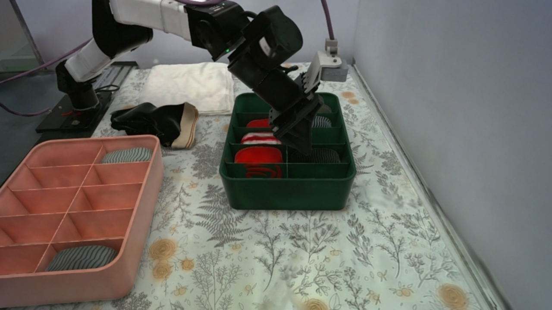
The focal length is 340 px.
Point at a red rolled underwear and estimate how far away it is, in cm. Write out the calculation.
Location: (270, 157)
Endpoints: (236, 154), (281, 154)
Size in pixels = 281 − 236 = 45 px
Real size ≈ 9.0 cm
Depth = focal length × real size / size in pixels = 340 × 9.0 / 45 = 68.0 cm
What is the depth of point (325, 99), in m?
0.817
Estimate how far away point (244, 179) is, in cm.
57.1
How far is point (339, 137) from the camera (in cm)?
73.6
